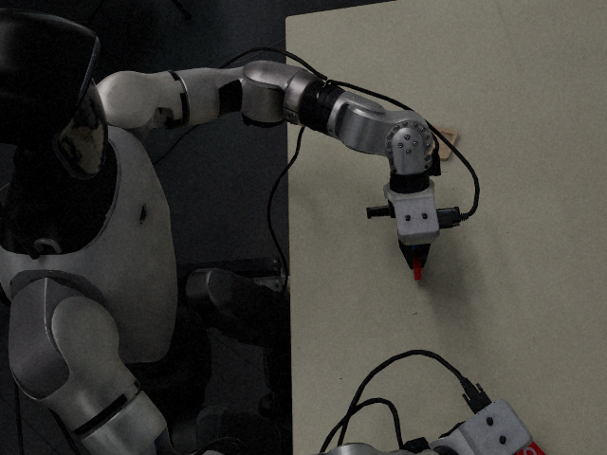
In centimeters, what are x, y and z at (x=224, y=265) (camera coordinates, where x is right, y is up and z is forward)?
(-21.8, -10.6, 171.8)

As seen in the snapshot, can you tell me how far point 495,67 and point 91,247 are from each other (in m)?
0.780

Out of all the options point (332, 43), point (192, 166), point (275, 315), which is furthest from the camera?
point (192, 166)

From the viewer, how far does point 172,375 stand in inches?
34.76

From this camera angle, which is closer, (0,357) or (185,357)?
(185,357)

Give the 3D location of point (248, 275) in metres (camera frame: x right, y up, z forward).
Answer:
(-0.153, -0.132, 1.719)

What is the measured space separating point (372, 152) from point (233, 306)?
15.75 inches

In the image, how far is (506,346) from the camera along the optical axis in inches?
31.40

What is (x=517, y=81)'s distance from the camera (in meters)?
1.053

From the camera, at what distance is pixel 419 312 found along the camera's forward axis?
843 mm

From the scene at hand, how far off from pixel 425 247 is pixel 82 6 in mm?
1779

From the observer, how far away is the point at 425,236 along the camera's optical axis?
725mm

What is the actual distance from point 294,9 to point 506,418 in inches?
86.81

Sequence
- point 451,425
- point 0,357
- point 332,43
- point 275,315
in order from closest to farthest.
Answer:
point 451,425, point 275,315, point 332,43, point 0,357

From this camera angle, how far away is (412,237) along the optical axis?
28.59 inches

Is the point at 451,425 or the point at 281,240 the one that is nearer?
the point at 451,425

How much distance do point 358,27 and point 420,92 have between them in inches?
8.62

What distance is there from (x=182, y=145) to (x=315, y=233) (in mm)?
1349

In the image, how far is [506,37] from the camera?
111.6 centimetres

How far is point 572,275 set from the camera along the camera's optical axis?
2.750 feet

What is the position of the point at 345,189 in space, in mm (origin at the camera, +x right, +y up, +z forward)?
(66, 60, 982)

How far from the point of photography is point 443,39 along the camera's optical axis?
1.140 metres

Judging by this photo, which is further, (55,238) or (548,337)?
(548,337)
